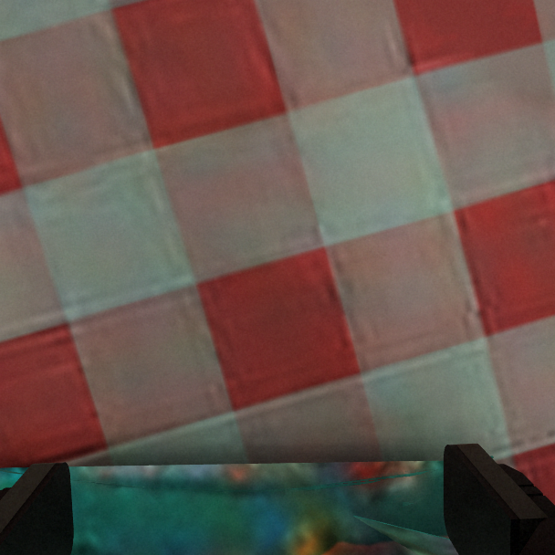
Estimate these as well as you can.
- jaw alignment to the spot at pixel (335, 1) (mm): right: 23, up: 124
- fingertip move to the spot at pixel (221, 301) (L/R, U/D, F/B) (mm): left: 11, up: 37, forward: 42
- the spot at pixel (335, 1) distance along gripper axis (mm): 43
